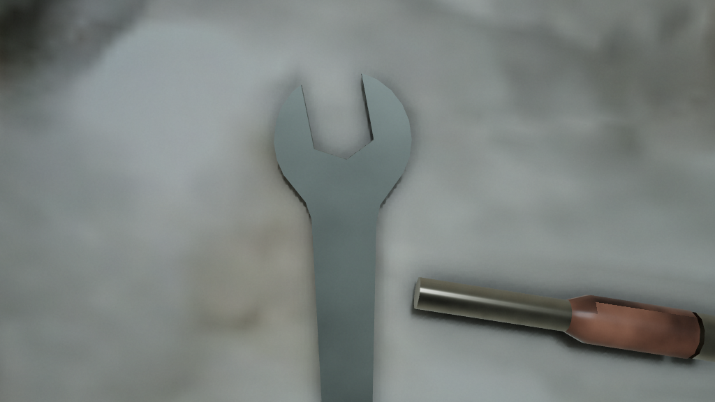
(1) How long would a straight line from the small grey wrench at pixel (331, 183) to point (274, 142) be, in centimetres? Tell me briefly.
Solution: It comes to 1.3 centimeters.
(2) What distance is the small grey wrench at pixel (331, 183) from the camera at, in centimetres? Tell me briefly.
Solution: Approximately 11.0 centimeters.
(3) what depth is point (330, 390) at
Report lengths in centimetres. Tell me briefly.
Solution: About 11.5 centimeters.
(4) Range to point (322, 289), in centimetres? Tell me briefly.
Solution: Roughly 11.3 centimeters.
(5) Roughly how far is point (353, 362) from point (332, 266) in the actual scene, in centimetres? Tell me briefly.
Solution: approx 1.9 centimeters
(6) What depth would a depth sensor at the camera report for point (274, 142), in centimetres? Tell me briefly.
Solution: Somewhere near 10.9 centimeters.
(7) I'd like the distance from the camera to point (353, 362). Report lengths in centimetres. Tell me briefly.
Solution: The camera is 11.5 centimeters from point (353, 362).
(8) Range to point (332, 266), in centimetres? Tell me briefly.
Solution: Point (332, 266) sits about 11.2 centimeters away.
